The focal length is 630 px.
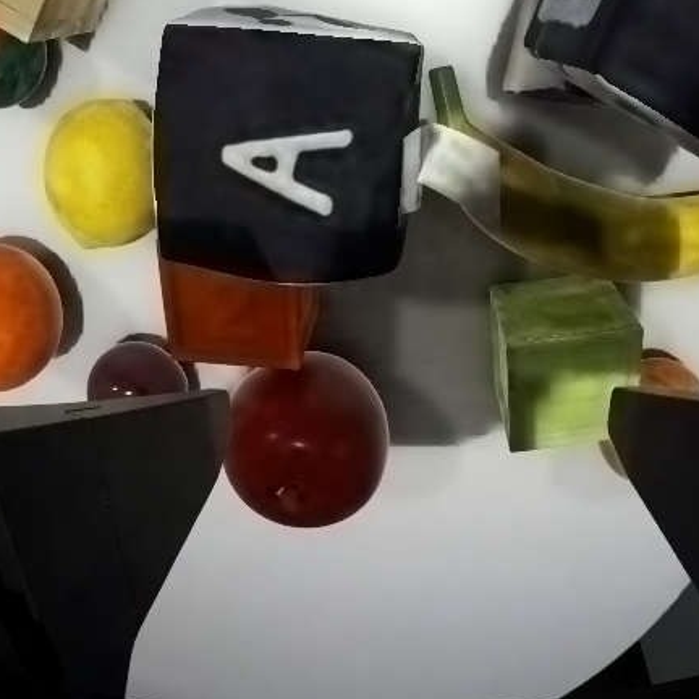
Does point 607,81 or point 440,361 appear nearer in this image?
point 607,81

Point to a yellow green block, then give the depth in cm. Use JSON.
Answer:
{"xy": [550, 364], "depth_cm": 23.8}

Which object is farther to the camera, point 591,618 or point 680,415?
point 591,618

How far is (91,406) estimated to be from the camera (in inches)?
3.45

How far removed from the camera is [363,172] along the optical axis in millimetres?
174

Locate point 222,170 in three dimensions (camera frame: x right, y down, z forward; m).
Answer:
(-0.038, -0.051, 0.176)

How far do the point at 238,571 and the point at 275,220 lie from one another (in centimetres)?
29.8

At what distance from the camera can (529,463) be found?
33.3 cm

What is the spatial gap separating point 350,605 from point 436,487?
0.130 m

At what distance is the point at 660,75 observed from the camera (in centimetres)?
8.4

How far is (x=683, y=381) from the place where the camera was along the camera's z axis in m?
0.263

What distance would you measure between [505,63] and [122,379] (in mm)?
215

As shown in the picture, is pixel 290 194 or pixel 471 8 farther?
pixel 471 8

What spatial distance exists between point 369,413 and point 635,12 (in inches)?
8.11

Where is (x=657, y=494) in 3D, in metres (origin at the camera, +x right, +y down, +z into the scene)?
(0.054, 0.028, 0.103)

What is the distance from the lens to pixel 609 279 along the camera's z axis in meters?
0.240

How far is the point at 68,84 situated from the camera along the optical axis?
9.70 inches

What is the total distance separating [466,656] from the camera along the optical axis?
44.4cm
